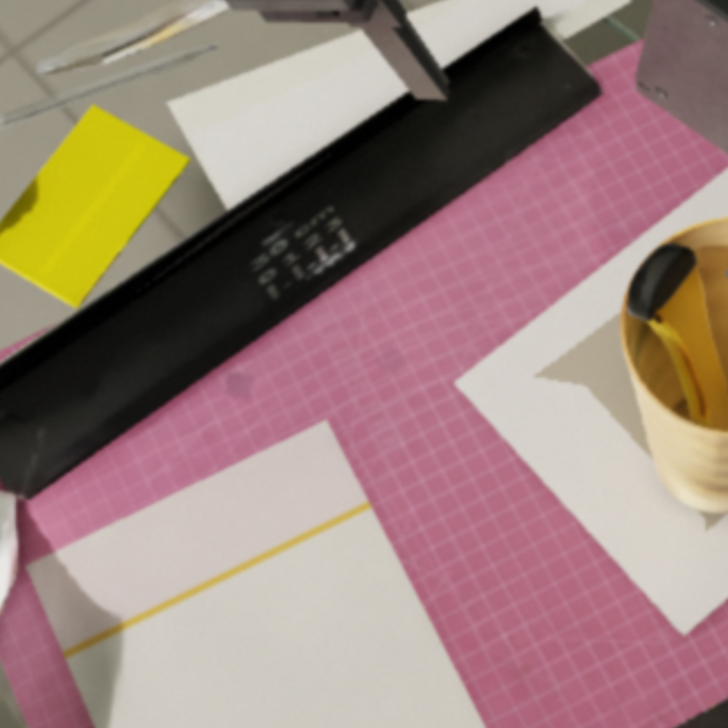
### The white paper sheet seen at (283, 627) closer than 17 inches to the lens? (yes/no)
no

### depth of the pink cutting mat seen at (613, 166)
36.8 inches

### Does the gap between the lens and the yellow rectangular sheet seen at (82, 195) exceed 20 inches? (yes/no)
yes

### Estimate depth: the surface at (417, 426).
35.1 inches

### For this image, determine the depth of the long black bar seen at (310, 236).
36.6 inches

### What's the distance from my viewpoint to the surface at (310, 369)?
35.7 inches

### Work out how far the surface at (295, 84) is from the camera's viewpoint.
38.1 inches

